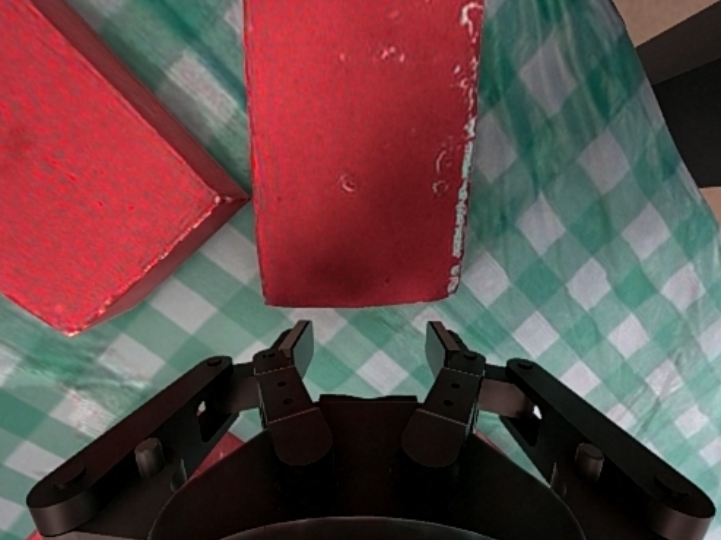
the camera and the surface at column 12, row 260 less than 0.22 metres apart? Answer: Yep.
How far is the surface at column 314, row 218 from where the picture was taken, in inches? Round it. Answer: That's 6 inches.
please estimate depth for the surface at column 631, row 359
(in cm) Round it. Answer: I'd say 24 centimetres.
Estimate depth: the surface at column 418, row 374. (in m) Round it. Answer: It's roughly 0.22 metres from the lens.
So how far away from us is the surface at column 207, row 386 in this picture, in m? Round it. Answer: Roughly 0.09 metres from the viewpoint.
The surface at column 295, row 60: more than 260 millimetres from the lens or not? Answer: Nope.
